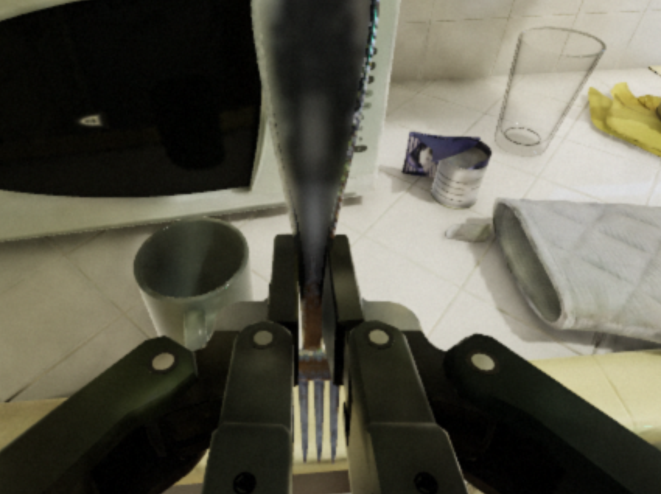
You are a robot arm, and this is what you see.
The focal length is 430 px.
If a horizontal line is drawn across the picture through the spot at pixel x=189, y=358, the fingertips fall above it.
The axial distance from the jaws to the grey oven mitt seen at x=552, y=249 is 190 millimetres.
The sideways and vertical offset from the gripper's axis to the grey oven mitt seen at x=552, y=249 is 213 millimetres right and 124 millimetres down.
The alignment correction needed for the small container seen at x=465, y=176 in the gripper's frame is 175 millimetres right and 106 millimetres down.
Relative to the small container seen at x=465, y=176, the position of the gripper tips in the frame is lower.
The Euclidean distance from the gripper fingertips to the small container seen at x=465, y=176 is 363 millimetres.
